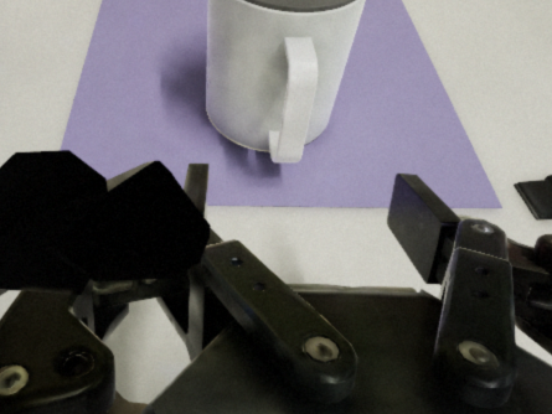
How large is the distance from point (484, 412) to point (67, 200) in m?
0.08

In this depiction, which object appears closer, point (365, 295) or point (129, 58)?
point (365, 295)

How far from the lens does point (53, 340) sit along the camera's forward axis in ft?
0.26

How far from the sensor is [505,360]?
0.270 ft

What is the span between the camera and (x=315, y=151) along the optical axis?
0.956 feet

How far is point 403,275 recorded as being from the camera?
0.25m

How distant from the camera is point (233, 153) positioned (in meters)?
0.28

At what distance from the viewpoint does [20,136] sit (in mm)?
269

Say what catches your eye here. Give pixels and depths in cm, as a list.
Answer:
- white mug (297, 63): 20.8 cm

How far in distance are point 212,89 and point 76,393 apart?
0.734 ft

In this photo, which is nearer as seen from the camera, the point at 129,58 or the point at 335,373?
the point at 335,373

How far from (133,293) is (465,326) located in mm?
77

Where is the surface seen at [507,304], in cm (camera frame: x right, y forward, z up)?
(4.3, 9.6, -1.7)

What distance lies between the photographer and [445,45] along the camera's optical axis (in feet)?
1.25

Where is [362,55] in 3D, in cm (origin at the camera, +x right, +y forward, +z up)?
(6.4, 35.5, 12.0)

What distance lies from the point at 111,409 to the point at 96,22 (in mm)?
336

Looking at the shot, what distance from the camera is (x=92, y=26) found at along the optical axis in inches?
13.36
